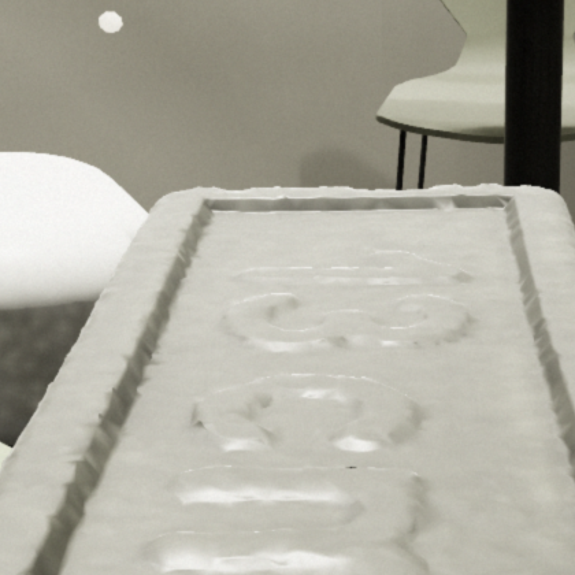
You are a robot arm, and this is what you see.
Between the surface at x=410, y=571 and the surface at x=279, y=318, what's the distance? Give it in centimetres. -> 5.0 cm
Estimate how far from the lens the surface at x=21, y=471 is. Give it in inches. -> 4.2 in
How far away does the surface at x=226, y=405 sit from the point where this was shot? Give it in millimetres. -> 120 mm
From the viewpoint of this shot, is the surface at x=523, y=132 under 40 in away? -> no
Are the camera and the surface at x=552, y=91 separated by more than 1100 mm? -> yes
